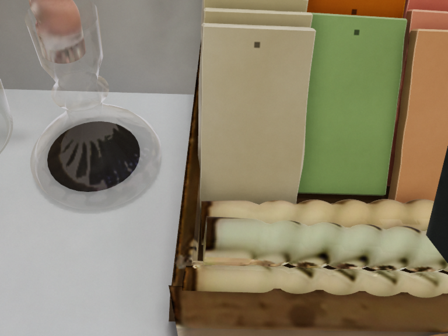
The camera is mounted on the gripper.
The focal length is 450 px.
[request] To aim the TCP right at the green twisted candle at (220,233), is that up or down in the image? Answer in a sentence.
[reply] The gripper should go down.
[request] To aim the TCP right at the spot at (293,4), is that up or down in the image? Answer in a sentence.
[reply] The gripper should go up.
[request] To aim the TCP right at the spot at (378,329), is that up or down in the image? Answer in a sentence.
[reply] The gripper should go down.
